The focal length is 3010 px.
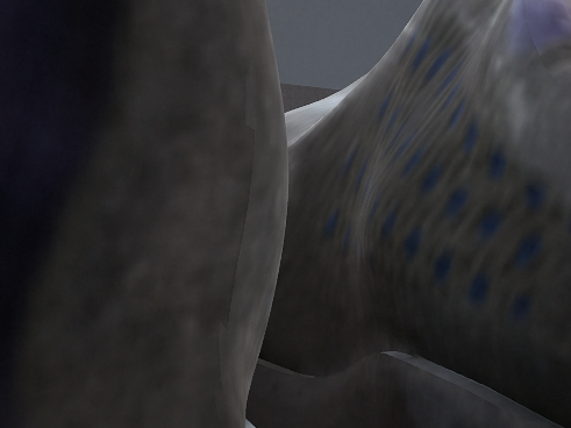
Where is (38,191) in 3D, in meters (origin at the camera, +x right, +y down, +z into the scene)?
(-0.024, -0.002, 0.292)

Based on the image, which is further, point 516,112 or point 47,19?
point 516,112

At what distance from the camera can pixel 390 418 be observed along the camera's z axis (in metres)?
0.387

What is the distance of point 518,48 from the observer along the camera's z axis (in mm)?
373

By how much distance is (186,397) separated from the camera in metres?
0.310

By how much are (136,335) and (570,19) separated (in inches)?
3.73

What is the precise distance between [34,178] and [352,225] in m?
0.138

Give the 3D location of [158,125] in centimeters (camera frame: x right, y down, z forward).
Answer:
(-1.3, -0.9, 29.8)

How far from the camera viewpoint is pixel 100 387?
11.83 inches

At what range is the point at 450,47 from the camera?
0.421 meters

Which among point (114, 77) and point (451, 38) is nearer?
point (114, 77)

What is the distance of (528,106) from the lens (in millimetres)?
366

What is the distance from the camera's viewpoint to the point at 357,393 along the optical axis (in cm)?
40.5

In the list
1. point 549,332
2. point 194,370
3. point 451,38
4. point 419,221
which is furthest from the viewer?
point 451,38

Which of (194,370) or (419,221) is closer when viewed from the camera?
(194,370)

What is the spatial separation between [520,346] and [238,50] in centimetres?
6.5

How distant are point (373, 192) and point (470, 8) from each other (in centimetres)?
3.5

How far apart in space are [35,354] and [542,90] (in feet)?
0.309

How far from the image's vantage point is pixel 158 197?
0.301 metres

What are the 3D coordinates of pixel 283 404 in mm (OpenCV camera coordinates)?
(0, 27, 432)

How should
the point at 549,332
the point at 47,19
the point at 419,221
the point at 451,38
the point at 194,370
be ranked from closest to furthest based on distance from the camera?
the point at 47,19, the point at 194,370, the point at 549,332, the point at 419,221, the point at 451,38

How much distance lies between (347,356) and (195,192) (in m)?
0.121

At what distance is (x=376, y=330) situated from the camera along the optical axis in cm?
40.7
